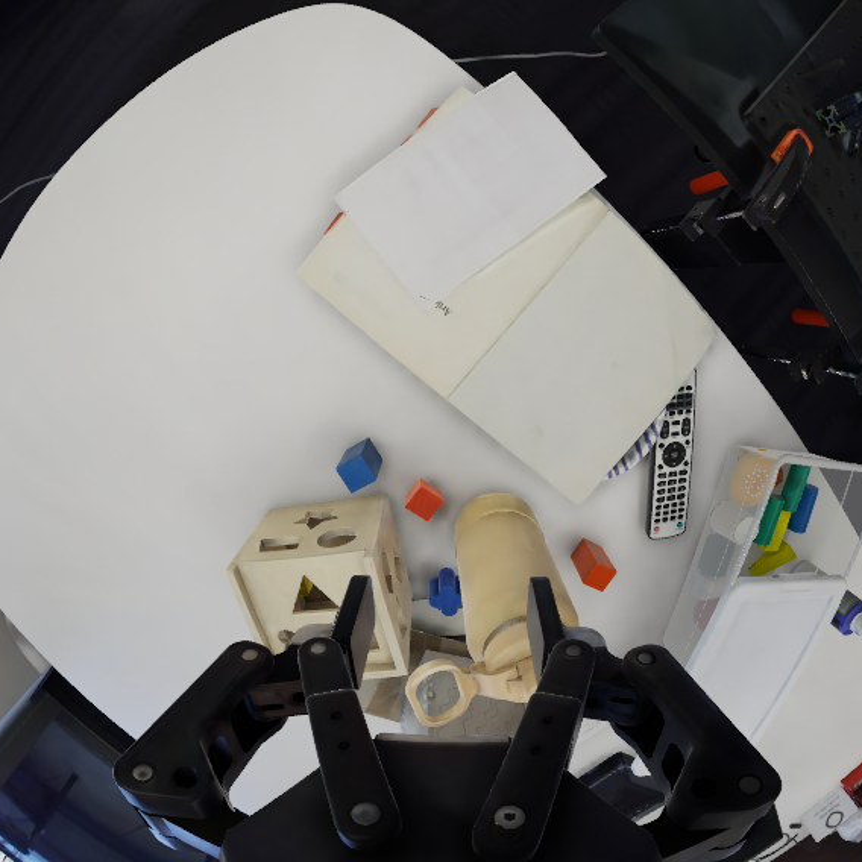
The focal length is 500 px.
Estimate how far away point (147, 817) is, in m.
0.061
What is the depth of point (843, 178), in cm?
33.6
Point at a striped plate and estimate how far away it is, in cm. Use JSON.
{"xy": [632, 456], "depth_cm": 50.0}
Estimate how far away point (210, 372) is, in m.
0.497
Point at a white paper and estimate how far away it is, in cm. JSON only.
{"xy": [459, 160], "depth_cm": 43.3}
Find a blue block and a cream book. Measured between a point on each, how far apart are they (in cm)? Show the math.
Blue block: at (352, 462), depth: about 45.9 cm
Cream book: at (571, 375), depth: about 47.1 cm
Gap in the image plane: about 22.2 cm
Depth gap = 47.1 - 45.9 = 1.2 cm
Total distance = sqrt(gap in the image plane^2 + depth gap^2) = sqrt(22.2^2 + 1.2^2) = 22.2 cm
